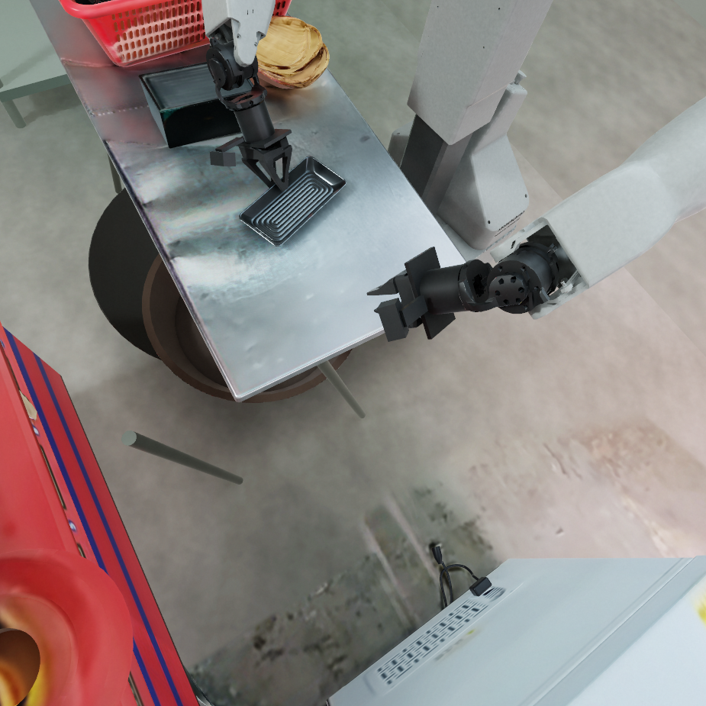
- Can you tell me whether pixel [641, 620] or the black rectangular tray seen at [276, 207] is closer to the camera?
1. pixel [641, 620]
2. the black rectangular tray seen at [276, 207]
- 1
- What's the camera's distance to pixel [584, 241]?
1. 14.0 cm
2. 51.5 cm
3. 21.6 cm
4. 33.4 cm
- 2
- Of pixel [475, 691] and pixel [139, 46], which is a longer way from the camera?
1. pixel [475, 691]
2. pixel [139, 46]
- 2
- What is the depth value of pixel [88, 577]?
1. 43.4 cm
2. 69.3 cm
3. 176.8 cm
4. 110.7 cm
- 2
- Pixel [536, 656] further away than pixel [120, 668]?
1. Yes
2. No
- 1
